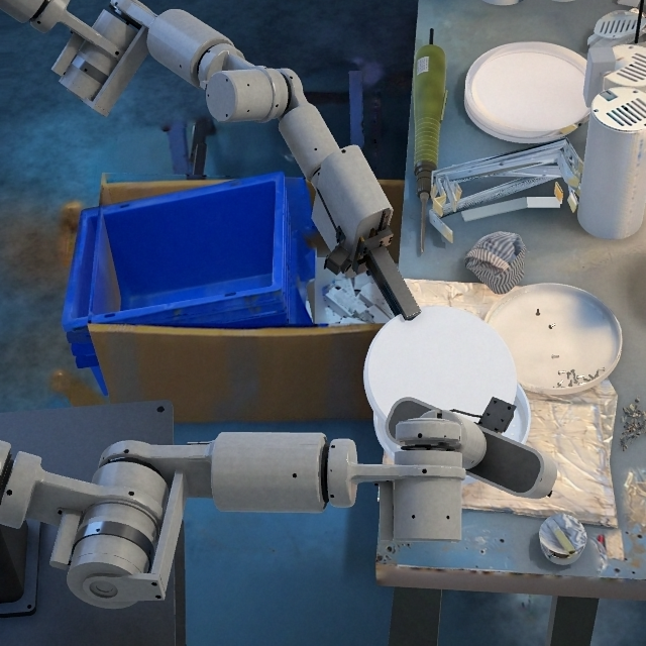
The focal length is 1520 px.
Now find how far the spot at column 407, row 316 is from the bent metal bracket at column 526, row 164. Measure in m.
~0.36 m
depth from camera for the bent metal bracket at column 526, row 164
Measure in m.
~1.94 m
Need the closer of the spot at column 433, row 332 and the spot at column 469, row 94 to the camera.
the spot at column 433, row 332
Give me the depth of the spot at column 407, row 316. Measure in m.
~1.70 m
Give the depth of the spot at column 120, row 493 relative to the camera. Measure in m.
~1.31 m
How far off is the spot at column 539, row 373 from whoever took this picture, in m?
~1.77 m
